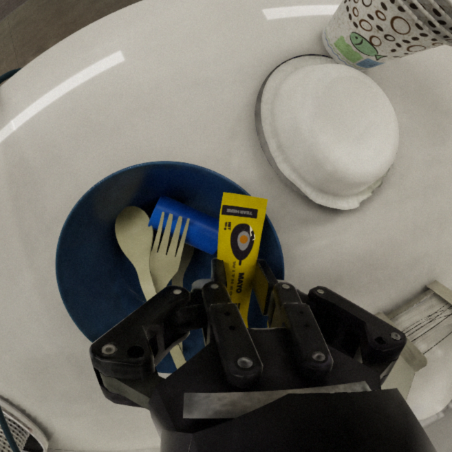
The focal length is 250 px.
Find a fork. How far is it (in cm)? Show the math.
Position in the image: (166, 263)
Endpoints: (152, 250), (180, 257)
Apparent span = sqrt((180 - 152)^2 + (257 - 250)^2) = 29 px
Actual span ≈ 2.4 cm
Depth = focal length * actual span / apparent span = 250 * 2.4 / 29 = 20.7 cm
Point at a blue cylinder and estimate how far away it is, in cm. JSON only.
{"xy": [208, 232], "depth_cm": 20.1}
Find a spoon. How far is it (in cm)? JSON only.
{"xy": [132, 235], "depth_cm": 21.3}
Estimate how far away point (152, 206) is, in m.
0.222
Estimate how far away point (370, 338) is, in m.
0.086
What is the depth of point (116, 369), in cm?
7.8
